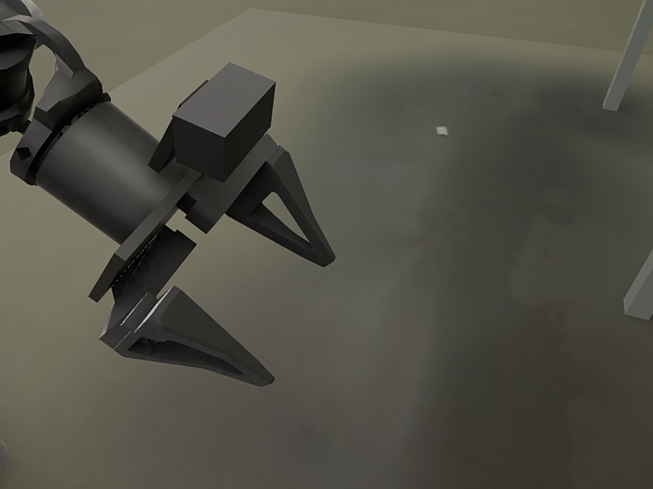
the spot at pixel 216,324 observed depth	23 cm
the spot at pixel 166,132 camera distance	21 cm
the spot at pixel 76,126 camera depth	23 cm
the spot at pixel 147,172 depth estimate	24 cm
depth at the spot at pixel 259,83	20 cm
